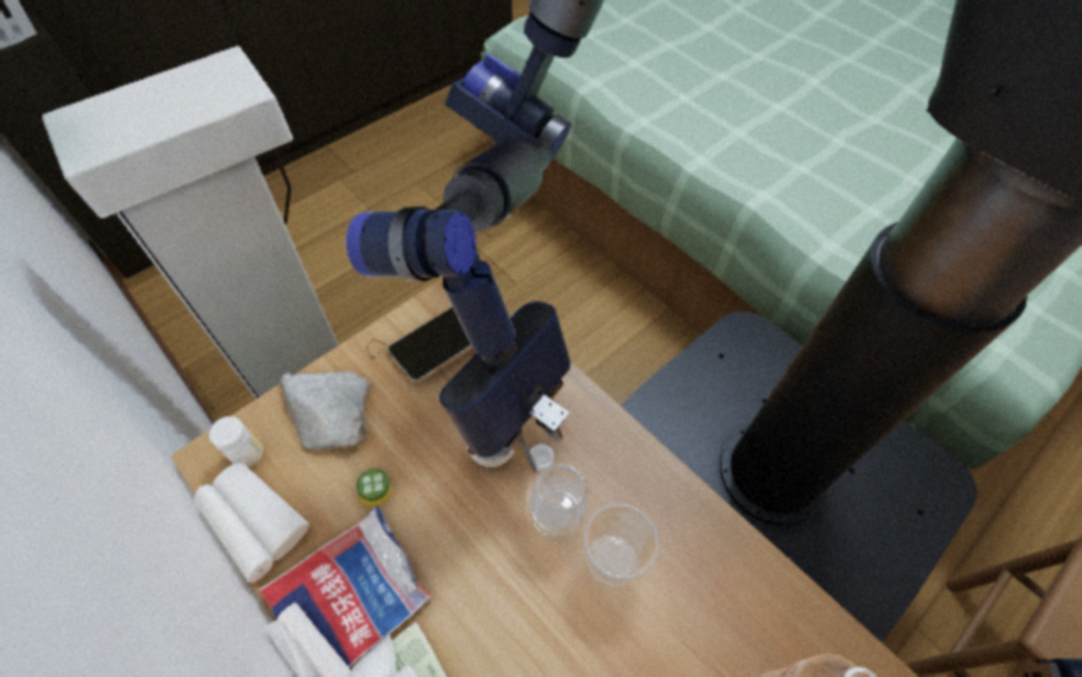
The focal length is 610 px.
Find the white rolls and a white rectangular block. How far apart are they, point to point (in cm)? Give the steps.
White rolls: pixel (267, 517), depth ≈ 70.7 cm
White rectangular block: pixel (191, 143), depth ≈ 69.9 cm
Offset across the image ≈ 43.6 cm
Depth offset = 70.7 − 69.9 = 0.8 cm
Distance = √(offset across the image² + depth offset²) = √(43.6² + 0.8²) = 43.6 cm
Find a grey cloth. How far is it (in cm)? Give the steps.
Pixel: (322, 403)
Edges: (289, 411), (363, 409)
Size in pixels = √((363 − 289)² + (411 − 409)²) = 74 px
Real size ≈ 9.7 cm
Depth = focal length × real size / size in pixels = 610 × 9.7 / 74 = 80.0 cm
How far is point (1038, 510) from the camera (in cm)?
152.0
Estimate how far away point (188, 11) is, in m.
1.654
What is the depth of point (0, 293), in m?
0.607
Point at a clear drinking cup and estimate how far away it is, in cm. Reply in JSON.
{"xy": [633, 552], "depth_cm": 71.0}
